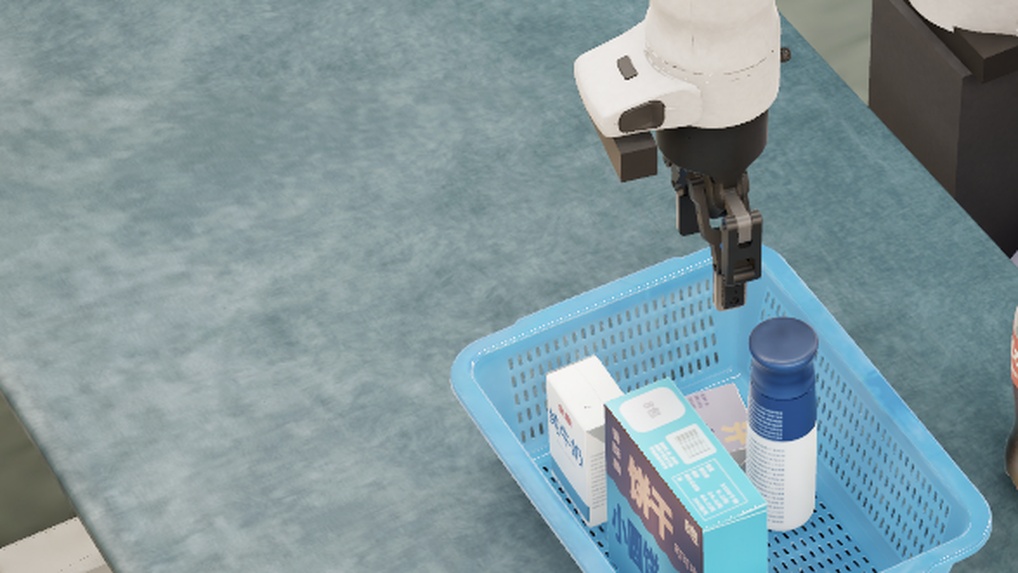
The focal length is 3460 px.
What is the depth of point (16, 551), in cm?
341.4
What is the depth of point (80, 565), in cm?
340.0
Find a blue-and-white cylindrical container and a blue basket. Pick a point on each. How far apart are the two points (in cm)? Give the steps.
Blue-and-white cylindrical container: pixel (776, 438), depth ≈ 242.0 cm
Blue basket: pixel (481, 372), depth ≈ 248.7 cm
Difference in the image plane ≈ 21.5 cm
Depth difference = 248.7 - 242.0 = 6.7 cm
Distance = sqrt(difference in the image plane^2 + depth difference^2) = sqrt(21.5^2 + 6.7^2) = 22.5 cm
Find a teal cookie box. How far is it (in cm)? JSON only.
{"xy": [673, 549], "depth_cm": 234.8}
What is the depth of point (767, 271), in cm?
253.8
